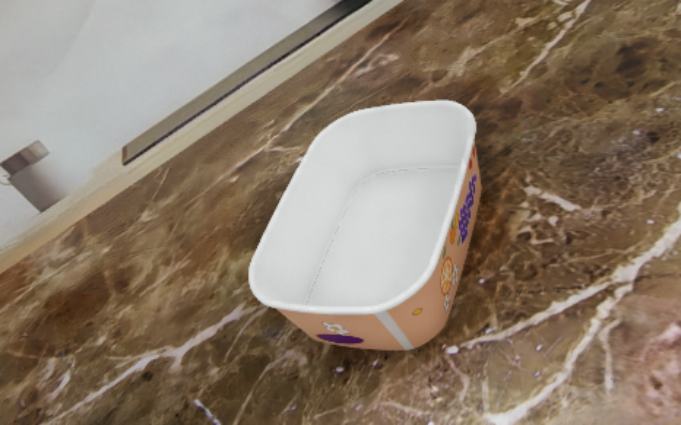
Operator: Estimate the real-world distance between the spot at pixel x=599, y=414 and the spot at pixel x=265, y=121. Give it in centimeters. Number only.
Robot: 40.1
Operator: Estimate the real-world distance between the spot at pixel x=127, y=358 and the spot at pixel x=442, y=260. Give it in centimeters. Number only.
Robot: 24.6
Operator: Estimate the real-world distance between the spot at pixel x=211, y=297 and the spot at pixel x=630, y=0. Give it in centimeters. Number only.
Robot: 39.8
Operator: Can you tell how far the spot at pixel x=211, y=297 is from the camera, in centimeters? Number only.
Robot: 44.7
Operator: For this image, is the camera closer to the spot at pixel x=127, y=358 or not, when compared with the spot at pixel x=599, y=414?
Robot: no
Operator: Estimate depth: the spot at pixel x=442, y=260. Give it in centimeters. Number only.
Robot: 32.8
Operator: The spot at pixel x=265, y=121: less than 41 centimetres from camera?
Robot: no
